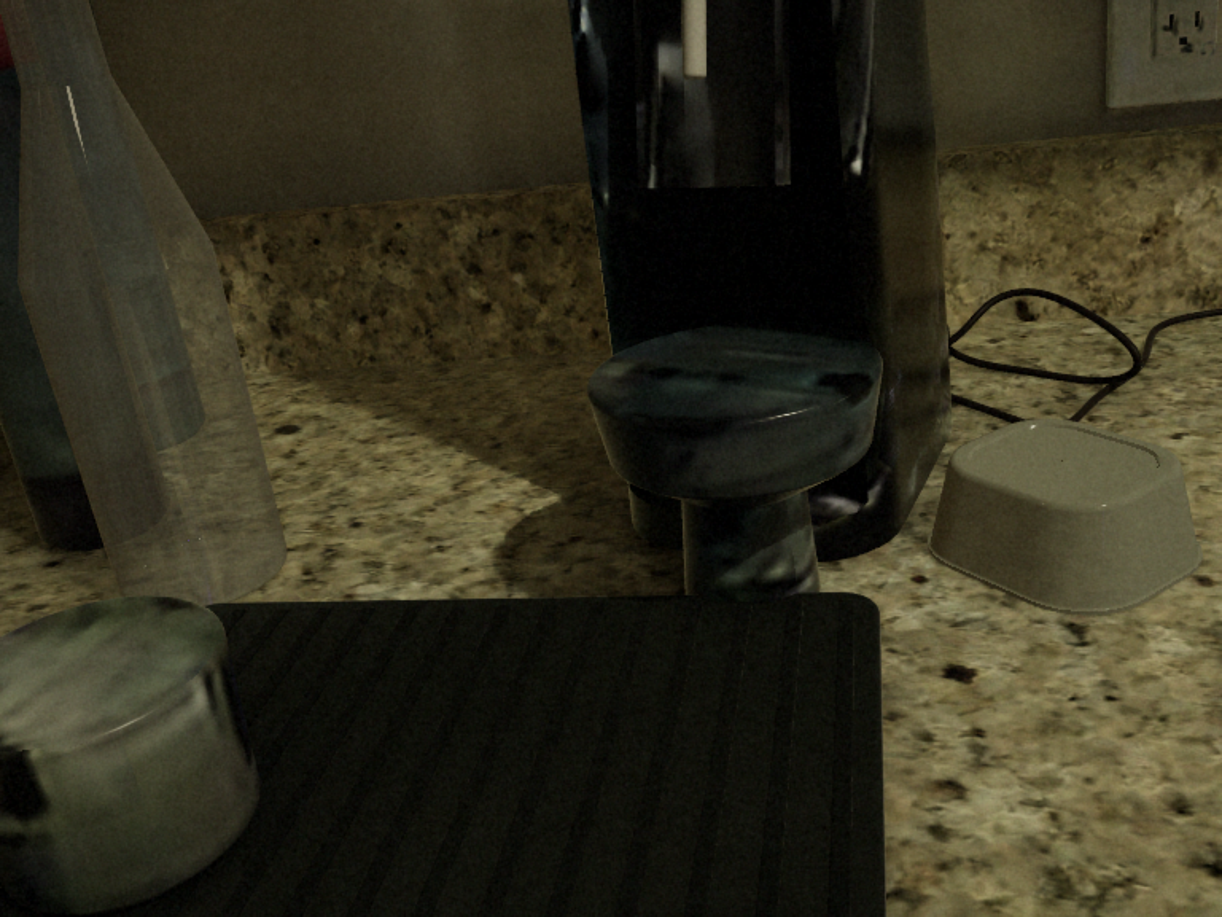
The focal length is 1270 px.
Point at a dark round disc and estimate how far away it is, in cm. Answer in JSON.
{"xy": [721, 440], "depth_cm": 42.4}
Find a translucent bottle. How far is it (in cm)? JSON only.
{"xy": [137, 387], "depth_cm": 50.9}
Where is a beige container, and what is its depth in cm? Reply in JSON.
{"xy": [1042, 484], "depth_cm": 47.9}
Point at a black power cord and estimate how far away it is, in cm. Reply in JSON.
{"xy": [1081, 413], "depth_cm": 61.7}
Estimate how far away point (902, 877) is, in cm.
35.8
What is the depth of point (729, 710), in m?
0.419
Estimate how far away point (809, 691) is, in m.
0.425
